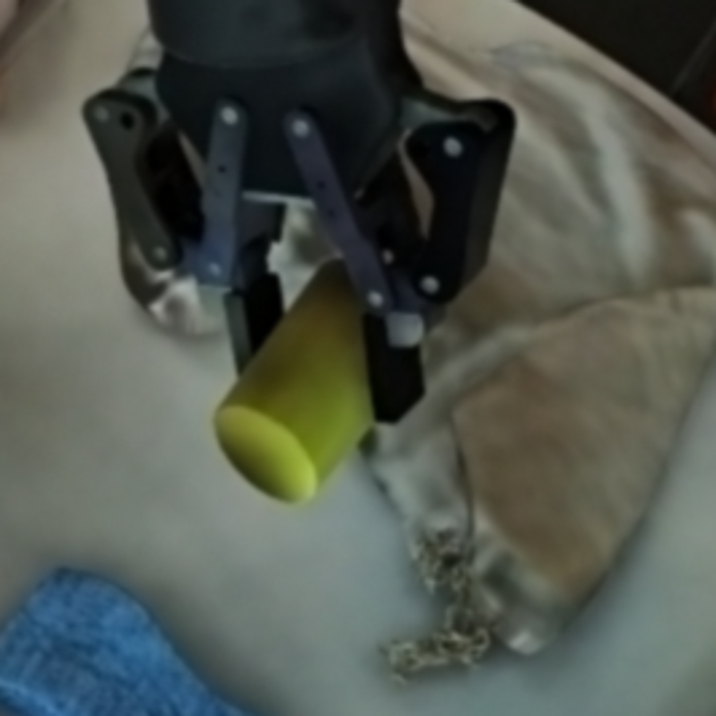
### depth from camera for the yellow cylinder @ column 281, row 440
76.6 cm.

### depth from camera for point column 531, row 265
112.9 cm.

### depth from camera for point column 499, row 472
105.0 cm.

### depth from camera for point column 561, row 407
108.2 cm.

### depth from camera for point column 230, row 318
79.9 cm.

